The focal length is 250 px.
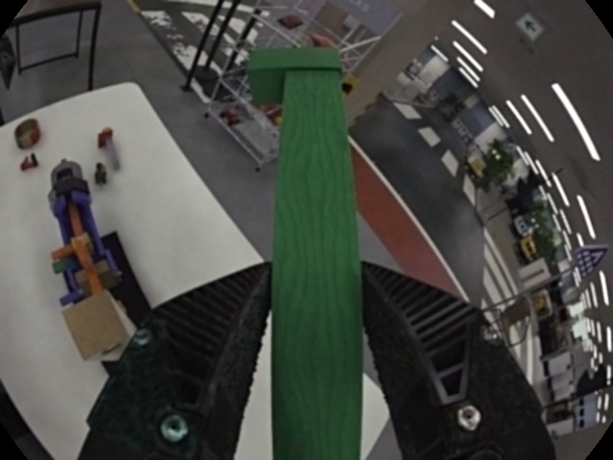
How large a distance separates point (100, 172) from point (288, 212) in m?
0.495

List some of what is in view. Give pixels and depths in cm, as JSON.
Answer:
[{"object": "long green beam", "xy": [313, 159], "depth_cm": 9.8}, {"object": "grey disc", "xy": [66, 184], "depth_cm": 23.0}, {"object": "orange lever", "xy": [73, 211], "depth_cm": 24.9}]

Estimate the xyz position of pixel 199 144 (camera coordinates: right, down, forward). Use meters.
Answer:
(-0.758, -0.608, 1.584)

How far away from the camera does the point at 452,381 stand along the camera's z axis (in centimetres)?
4.2

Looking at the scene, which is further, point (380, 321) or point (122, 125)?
point (122, 125)

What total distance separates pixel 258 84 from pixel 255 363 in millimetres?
143

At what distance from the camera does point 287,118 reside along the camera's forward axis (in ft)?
0.350

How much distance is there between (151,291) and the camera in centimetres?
37.0

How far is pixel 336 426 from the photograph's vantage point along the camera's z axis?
0.063 meters

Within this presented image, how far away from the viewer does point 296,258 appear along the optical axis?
0.275 ft

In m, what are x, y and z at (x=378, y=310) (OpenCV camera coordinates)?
(0.022, 0.024, 0.070)

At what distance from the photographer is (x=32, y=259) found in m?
0.246

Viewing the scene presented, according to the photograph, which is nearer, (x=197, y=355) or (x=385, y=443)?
(x=197, y=355)

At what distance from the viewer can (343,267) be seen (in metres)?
0.083

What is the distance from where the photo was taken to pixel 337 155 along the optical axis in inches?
3.89

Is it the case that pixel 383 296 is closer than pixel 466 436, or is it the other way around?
pixel 466 436

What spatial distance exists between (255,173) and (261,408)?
1578 millimetres

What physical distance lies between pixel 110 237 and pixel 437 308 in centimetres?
48.8
